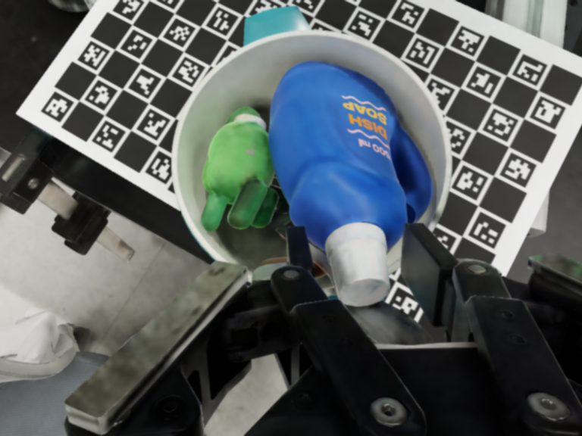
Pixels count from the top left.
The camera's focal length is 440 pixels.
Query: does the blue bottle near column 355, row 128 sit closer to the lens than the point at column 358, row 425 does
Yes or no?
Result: no
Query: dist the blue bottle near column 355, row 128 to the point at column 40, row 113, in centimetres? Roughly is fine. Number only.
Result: 20
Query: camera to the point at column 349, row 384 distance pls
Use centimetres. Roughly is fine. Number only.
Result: 8
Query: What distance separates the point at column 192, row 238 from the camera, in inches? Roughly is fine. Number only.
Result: 12
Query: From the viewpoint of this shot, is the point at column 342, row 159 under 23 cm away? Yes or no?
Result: yes
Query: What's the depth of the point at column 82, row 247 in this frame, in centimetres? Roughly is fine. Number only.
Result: 37
